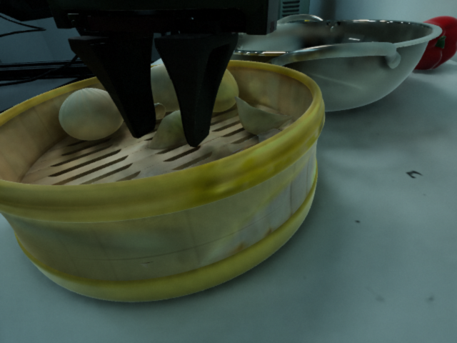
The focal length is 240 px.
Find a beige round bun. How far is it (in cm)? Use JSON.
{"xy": [91, 118], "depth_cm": 18.7}
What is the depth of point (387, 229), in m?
0.143
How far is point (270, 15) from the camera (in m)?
0.115
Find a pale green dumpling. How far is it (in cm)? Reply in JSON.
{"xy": [251, 118], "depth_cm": 18.8}
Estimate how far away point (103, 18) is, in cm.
12.8
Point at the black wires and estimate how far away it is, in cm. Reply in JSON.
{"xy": [33, 78], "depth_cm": 56.7}
